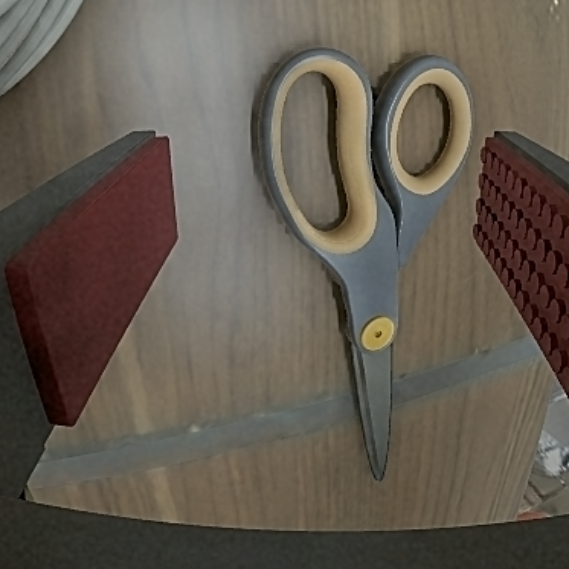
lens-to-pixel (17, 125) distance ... 15.1 centimetres
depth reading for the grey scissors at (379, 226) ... 19.0 centimetres
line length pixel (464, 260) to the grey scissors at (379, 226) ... 5.8 centimetres
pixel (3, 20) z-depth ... 10.5 centimetres
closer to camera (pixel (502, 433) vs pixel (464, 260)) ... pixel (464, 260)
